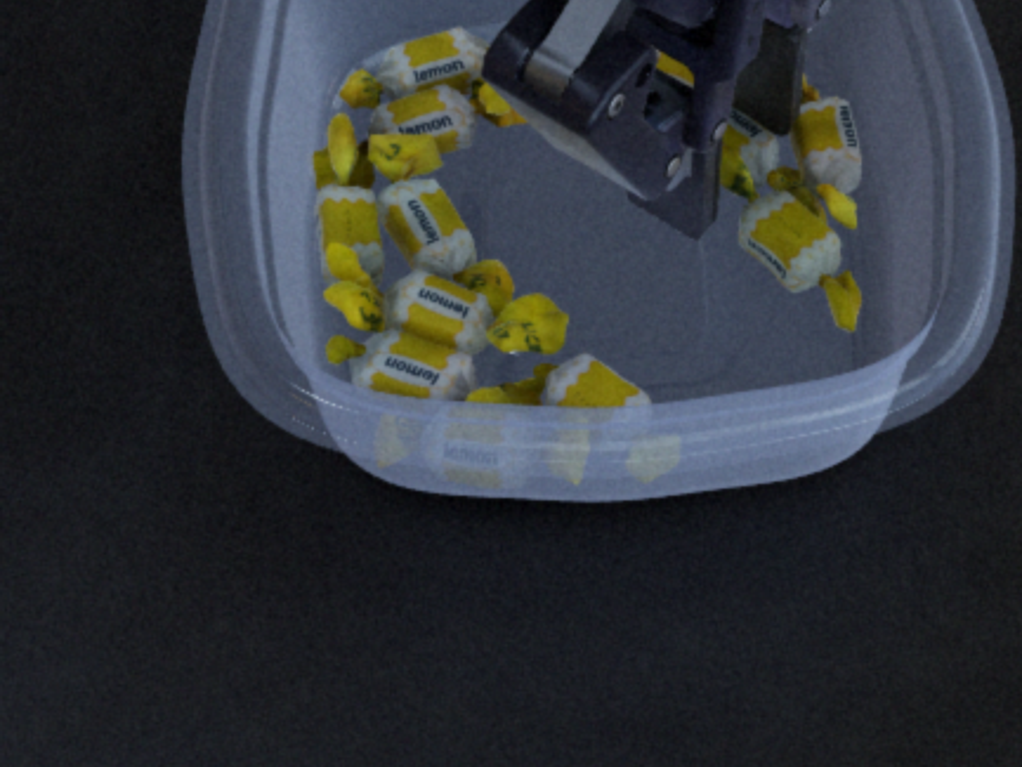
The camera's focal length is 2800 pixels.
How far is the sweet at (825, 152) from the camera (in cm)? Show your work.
Physical span ≈ 1.5 cm
Opposite edges: (795, 161), (859, 144)
Apparent span = √((859 − 795)² + (161 − 144)²) = 66 px
Distance = focal length × physical span / apparent span = 2800 × 1.5 / 66 = 63.6 cm
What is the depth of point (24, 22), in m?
0.68
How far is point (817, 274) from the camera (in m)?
0.64
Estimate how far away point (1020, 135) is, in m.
0.67
